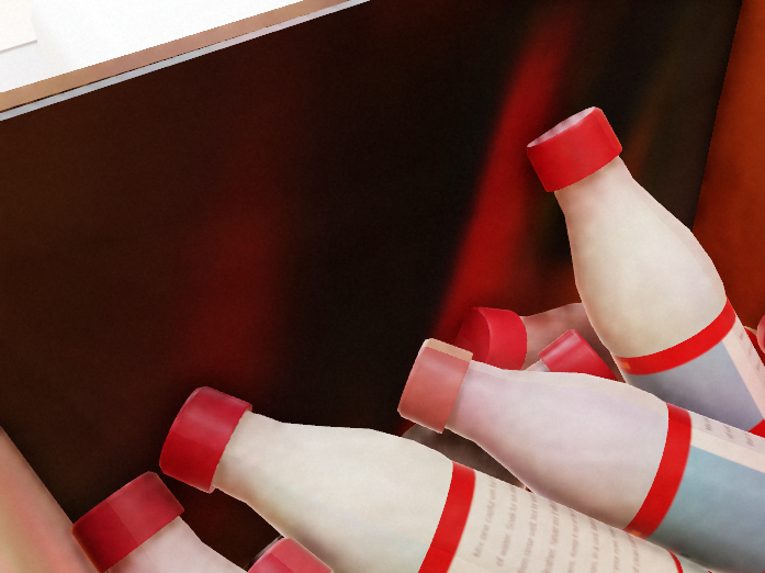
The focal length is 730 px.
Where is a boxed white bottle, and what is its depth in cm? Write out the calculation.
Location: (734, 529)
Opposite edges: (638, 537), (689, 410)
Apparent size = √((689 - 638)² + (537 - 410)²) = 137 px
Real size ≈ 3.7 cm
Depth = focal length · real size / apparent size = 730 · 3.7 / 137 = 19.7 cm
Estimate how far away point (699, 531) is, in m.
0.189
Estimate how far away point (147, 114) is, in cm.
14.6
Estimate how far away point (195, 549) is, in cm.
18.9
